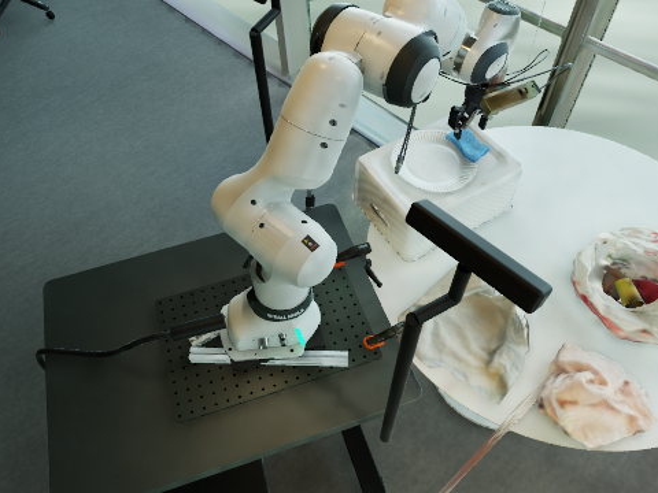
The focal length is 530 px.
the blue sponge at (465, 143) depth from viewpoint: 141.1 cm.
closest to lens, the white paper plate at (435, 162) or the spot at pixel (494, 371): The spot at pixel (494, 371).
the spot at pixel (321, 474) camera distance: 182.8 cm.
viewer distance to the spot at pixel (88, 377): 114.2 cm.
